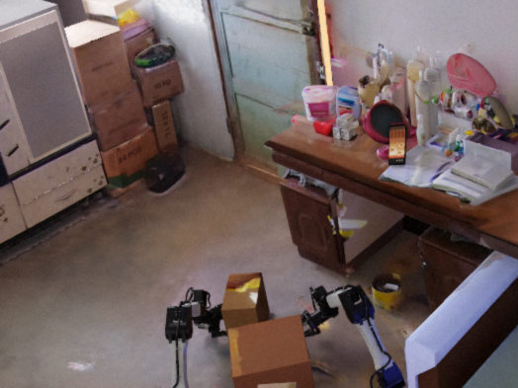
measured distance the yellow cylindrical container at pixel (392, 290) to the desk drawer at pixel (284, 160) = 0.7 meters
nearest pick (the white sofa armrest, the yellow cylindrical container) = The white sofa armrest
